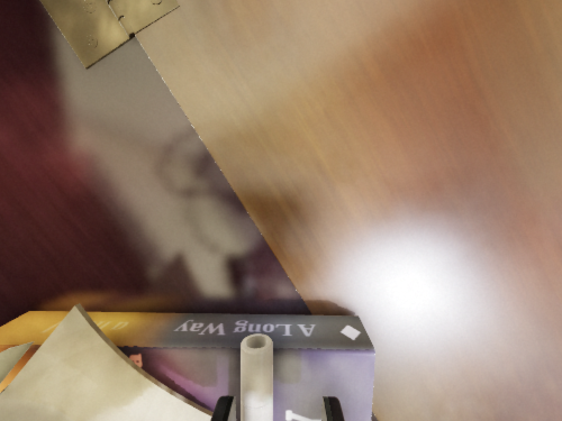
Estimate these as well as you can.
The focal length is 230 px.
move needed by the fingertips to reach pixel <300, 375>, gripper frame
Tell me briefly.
Go 1.0 cm to the right, 0.2 cm up and 1.7 cm forward.
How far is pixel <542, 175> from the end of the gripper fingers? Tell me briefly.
The fingertips are 18.6 cm from pixel <542, 175>.
